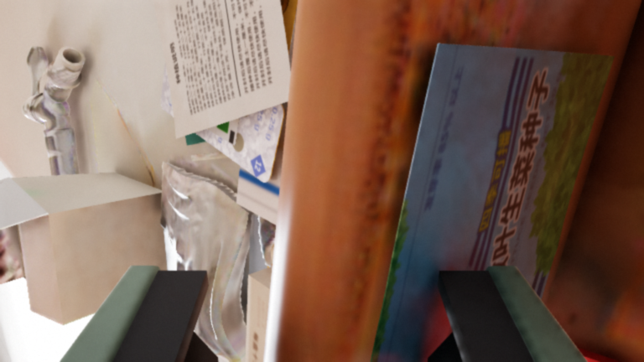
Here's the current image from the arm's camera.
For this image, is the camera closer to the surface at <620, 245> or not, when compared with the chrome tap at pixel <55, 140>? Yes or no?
yes
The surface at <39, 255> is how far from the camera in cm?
29.4
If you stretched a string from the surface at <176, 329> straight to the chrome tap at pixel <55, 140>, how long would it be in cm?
42.0
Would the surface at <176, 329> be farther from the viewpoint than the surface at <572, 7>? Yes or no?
no
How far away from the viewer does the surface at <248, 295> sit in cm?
24.3
